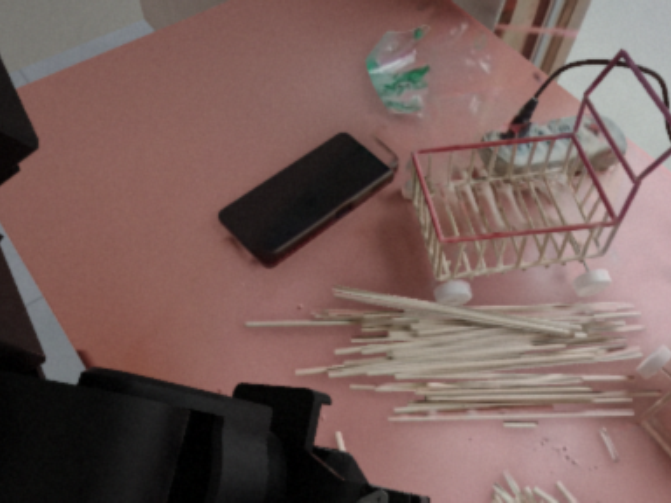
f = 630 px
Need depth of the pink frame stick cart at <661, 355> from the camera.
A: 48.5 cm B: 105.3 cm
A
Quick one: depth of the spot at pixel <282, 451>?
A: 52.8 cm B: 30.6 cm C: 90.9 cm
B
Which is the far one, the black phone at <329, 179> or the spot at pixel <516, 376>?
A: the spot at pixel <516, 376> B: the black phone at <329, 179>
B
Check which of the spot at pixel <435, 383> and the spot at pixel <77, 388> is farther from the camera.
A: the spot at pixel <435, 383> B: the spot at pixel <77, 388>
A
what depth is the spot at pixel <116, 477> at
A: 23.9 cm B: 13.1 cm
A
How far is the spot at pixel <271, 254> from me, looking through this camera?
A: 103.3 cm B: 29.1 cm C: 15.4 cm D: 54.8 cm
D
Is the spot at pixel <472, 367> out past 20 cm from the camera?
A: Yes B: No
A
